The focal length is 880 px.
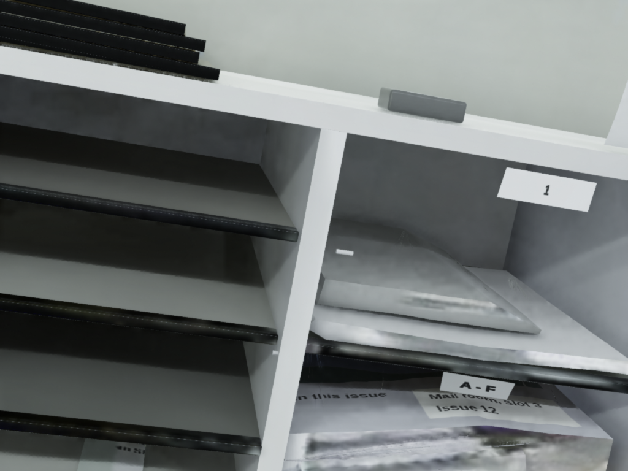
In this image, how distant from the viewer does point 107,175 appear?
1.913ft

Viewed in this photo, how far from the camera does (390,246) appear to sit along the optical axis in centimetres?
70.2

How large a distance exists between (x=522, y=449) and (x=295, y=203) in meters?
0.215

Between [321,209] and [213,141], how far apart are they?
0.305 meters

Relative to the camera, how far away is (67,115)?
0.758m

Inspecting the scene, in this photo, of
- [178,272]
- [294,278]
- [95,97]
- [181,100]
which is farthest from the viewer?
[95,97]

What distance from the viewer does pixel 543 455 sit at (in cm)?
56.6

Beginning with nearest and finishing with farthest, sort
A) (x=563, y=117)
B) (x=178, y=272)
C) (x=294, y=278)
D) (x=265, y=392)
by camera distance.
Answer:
(x=294, y=278), (x=265, y=392), (x=178, y=272), (x=563, y=117)

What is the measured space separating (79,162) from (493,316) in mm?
302

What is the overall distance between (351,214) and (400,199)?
48 millimetres

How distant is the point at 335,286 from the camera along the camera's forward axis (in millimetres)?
557

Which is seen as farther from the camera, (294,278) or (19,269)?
(19,269)

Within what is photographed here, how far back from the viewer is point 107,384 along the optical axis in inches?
22.54

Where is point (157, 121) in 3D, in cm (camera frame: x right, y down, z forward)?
(-13.7, -10.0, 77.0)

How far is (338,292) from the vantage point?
1.830 feet

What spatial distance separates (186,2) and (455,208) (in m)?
0.307

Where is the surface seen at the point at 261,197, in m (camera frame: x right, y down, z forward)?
(-0.036, -0.026, 0.609)

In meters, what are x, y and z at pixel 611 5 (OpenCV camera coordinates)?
(0.275, -0.212, 0.813)

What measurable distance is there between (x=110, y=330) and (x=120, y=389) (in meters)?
0.115

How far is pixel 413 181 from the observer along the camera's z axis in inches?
32.05

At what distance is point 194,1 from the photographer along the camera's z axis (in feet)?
2.497

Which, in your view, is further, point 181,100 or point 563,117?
point 563,117

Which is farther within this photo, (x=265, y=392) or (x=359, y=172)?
(x=359, y=172)
